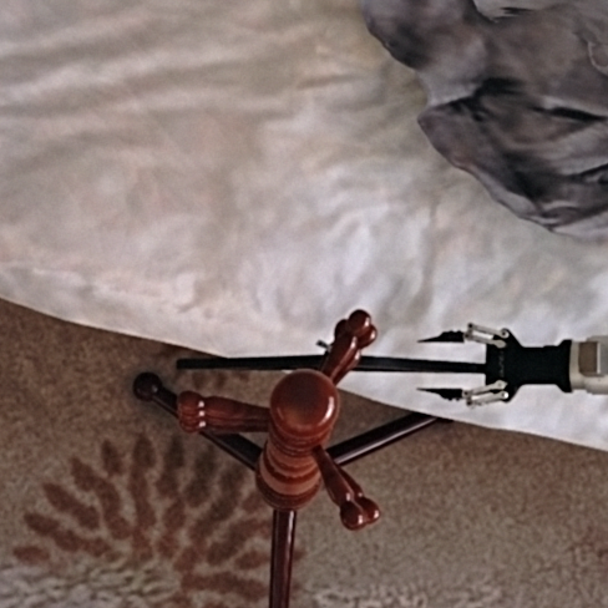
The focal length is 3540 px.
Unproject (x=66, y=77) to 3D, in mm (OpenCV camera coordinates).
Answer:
(-348, -331, 5198)

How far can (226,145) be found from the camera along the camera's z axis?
516.9 cm

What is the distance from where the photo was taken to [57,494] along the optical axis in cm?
572.0

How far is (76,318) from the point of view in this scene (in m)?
5.233

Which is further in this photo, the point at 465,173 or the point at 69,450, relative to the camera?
the point at 69,450

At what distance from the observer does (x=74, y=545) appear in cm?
570.9

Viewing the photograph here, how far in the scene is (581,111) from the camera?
5067 millimetres

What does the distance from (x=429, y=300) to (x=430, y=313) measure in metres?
0.019

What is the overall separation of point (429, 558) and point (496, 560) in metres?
0.108

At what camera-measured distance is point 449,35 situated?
16.796 feet

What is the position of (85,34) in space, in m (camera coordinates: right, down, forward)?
(-0.321, -0.396, 5.203)

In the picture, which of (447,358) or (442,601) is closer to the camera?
(447,358)

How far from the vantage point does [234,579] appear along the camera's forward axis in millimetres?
5695

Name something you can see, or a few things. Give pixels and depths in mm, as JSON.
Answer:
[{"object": "reddish-brown wooden clothes stand", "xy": [295, 424], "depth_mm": 3939}, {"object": "grey clothes", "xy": [543, 81], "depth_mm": 5068}, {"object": "black clothes hanger", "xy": [233, 364], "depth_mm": 4536}]

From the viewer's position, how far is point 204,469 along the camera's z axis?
571.8cm

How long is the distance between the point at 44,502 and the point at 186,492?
0.230 meters

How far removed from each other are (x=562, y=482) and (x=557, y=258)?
0.658 m
